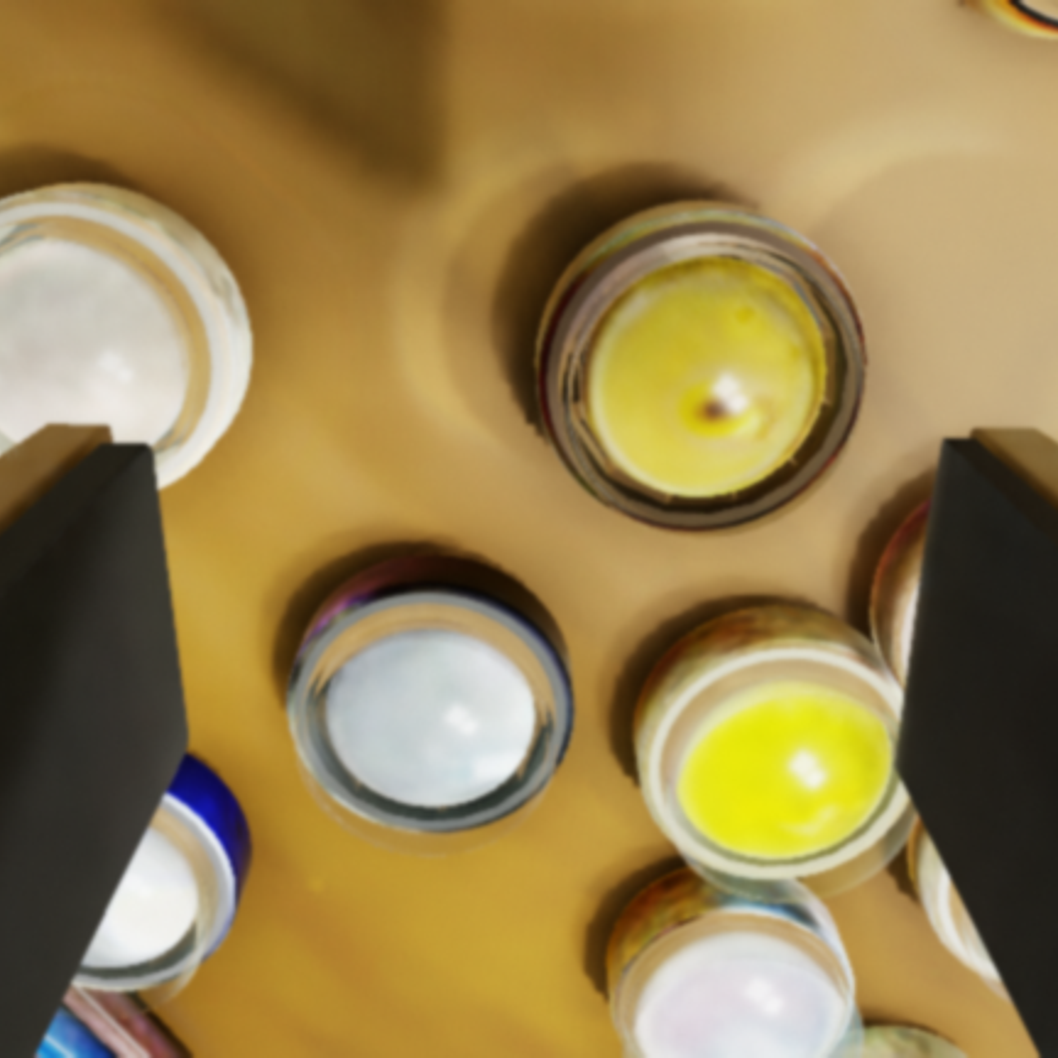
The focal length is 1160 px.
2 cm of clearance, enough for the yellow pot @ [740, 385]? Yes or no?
no
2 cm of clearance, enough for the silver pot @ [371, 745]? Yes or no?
no
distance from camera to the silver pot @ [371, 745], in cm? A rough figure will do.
15
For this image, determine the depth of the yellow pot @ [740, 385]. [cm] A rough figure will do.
13
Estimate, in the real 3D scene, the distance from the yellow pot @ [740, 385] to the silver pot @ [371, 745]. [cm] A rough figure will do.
6
